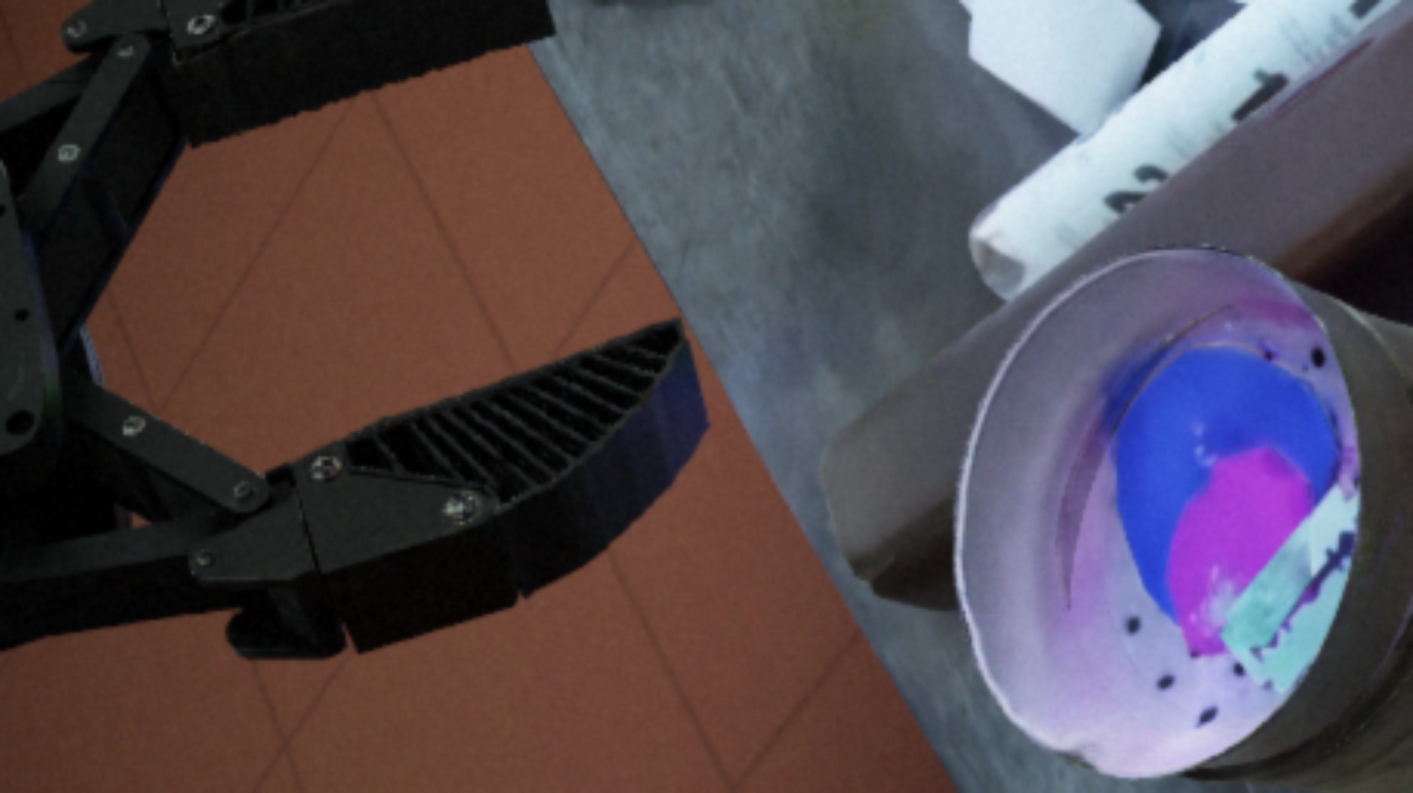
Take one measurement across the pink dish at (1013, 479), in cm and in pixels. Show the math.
Physical size ≈ 10.3 cm
Edges: (1183, 243), (1183, 771)
Size in pixels = 771 - 243 = 528 px
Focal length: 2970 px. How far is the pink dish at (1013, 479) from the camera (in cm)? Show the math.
Distance = focal length * physical size / size in pixels = 2970 * 10.3 / 528 = 57.9 cm
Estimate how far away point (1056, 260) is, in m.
0.71
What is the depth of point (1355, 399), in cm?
54.4
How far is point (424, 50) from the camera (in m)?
0.57
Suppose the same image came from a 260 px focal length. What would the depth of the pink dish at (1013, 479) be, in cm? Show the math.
Distance = focal length * physical size / size in pixels = 260 * 10.3 / 528 = 5.1 cm
